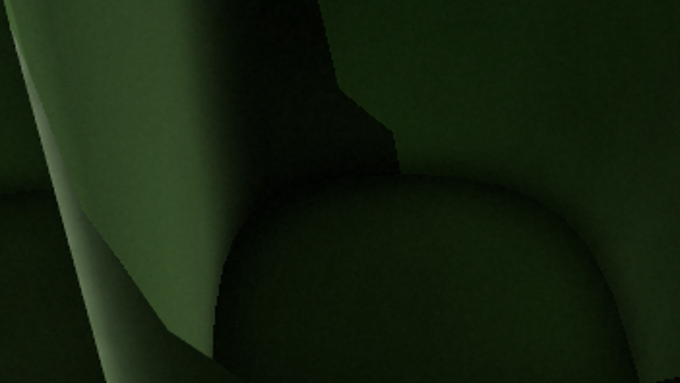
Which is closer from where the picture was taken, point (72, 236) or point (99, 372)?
point (72, 236)

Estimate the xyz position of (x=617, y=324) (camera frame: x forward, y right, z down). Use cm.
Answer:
(6.1, 1.4, 0.7)

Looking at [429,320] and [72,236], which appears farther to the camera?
[429,320]

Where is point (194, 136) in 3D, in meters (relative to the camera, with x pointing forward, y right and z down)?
(0.054, -0.007, -0.003)

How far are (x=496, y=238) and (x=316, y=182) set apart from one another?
0.037 ft

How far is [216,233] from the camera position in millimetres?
61

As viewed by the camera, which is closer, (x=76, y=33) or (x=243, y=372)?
(x=76, y=33)

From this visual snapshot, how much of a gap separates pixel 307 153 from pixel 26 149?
1.6cm

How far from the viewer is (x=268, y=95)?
63 mm

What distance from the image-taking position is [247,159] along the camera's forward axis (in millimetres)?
64

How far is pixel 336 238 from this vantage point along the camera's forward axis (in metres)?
0.065

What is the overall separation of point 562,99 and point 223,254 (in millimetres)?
20

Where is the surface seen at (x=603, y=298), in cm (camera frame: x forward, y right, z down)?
(6.2, 1.4, 0.6)

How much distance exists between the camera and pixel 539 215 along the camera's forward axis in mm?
66

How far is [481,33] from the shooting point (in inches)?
2.40

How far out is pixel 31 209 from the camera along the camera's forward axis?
6.7 cm

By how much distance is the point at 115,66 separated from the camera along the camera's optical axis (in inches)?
1.30

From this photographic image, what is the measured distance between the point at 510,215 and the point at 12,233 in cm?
2.9

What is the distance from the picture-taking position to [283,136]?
6.5 centimetres
